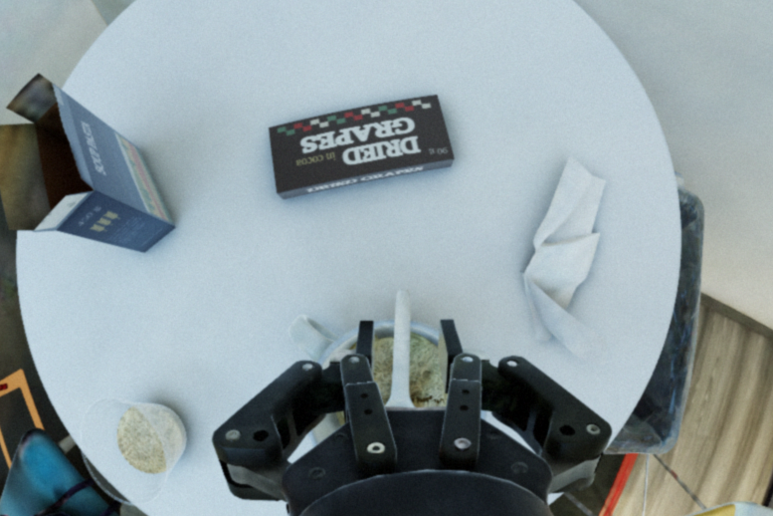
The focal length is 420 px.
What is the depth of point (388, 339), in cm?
31.9
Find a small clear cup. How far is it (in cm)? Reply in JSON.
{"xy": [96, 435], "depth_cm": 29.0}
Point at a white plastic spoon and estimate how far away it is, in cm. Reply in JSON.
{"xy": [402, 304], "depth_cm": 25.3}
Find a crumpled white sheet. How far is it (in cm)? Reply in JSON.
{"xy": [550, 292], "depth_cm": 35.3}
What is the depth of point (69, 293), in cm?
35.5
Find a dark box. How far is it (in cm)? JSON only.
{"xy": [405, 143], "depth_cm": 34.6}
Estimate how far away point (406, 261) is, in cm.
35.8
